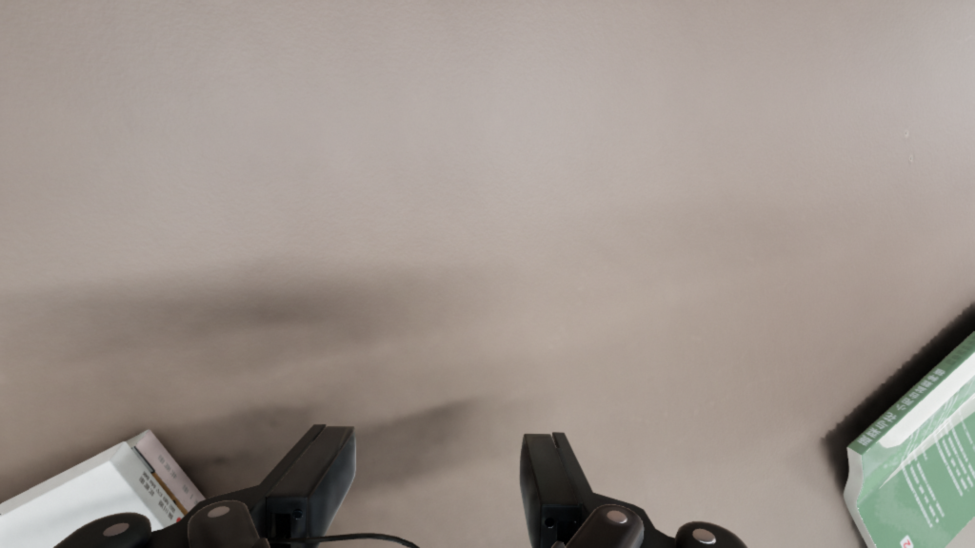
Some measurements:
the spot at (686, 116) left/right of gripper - Right
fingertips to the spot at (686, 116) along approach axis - 9.1 centimeters
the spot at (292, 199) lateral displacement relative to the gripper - Left: 7.0 centimeters
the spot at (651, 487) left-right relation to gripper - Right
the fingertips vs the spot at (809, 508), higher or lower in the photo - Higher
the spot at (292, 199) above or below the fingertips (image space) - Above
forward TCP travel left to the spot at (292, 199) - 3.4 centimeters
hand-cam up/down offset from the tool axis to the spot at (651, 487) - Down: 8.2 centimeters
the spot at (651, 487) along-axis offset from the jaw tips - 11.1 centimeters
